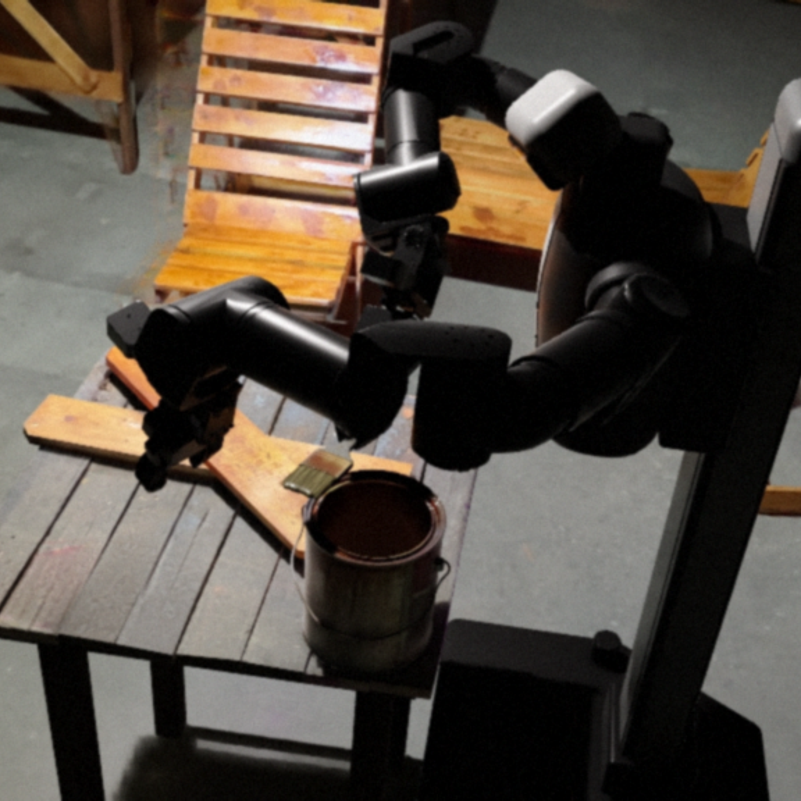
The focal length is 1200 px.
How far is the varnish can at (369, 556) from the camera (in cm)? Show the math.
True span ≈ 25.4 cm
Edge pixels: (362, 470), (379, 674)
Span in pixels = √((379 - 362)² + (674 - 470)²) = 205 px
Depth = focal length · true span / span in pixels = 1200 · 25.4 / 205 = 148.7 cm
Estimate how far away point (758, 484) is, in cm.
160.8
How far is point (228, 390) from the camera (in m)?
1.208
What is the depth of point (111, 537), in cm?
163.8
